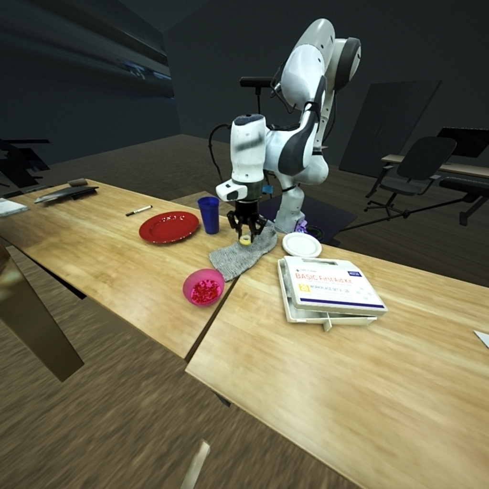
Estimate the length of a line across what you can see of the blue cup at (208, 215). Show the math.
Physical size ≈ 16.4 cm
Edge pixels: (208, 196), (208, 234)
Apparent size = 234 − 196 = 38 px
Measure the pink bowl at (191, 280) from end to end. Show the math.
Physical size ≈ 12.2 cm
Edge pixels: (189, 301), (218, 272)
Apparent size = √((218 − 189)² + (301 − 272)²) = 41 px
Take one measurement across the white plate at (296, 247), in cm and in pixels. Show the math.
Physical size ≈ 15.5 cm
Edge pixels: (282, 243), (321, 246)
Apparent size = √((321 − 282)² + (246 − 243)²) = 39 px
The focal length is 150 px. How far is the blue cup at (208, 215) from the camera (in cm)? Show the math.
Depth = focal length × physical size / apparent size = 150 × 16.4 / 38 = 64.7 cm
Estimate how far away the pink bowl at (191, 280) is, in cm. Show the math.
Depth = focal length × physical size / apparent size = 150 × 12.2 / 41 = 44.6 cm
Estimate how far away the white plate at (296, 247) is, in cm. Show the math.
Depth = focal length × physical size / apparent size = 150 × 15.5 / 39 = 59.6 cm
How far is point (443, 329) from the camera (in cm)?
41.0
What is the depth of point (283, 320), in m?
0.420
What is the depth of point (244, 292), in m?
0.484
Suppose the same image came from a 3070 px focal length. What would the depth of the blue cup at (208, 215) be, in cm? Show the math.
Depth = focal length × physical size / apparent size = 3070 × 16.4 / 38 = 1324.9 cm
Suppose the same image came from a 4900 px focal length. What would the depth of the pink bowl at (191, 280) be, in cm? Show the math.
Depth = focal length × physical size / apparent size = 4900 × 12.2 / 41 = 1458.0 cm
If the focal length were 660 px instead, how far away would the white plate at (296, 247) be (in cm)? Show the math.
Depth = focal length × physical size / apparent size = 660 × 15.5 / 39 = 262.3 cm
